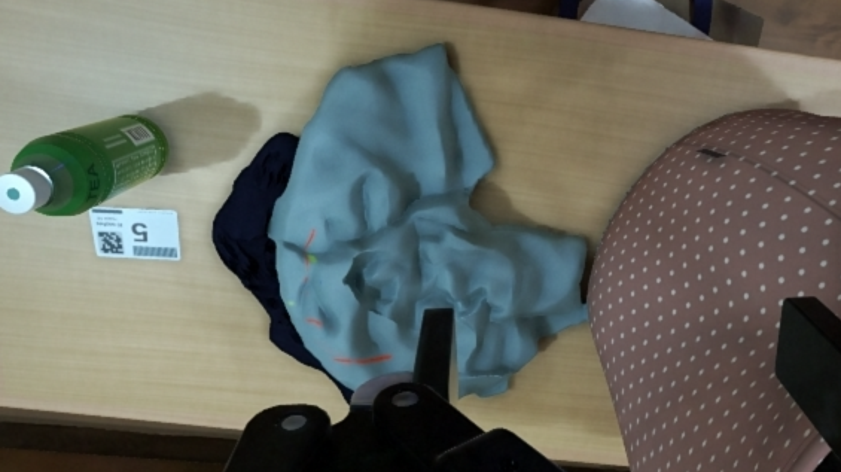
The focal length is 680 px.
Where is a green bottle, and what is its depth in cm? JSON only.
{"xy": [78, 186], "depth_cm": 52.3}
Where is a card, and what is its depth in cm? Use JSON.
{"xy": [125, 237], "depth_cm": 70.6}
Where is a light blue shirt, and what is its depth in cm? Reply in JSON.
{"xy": [398, 139], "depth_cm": 65.2}
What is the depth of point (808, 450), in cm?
33.4
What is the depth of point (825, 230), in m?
0.472
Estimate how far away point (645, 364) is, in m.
0.596
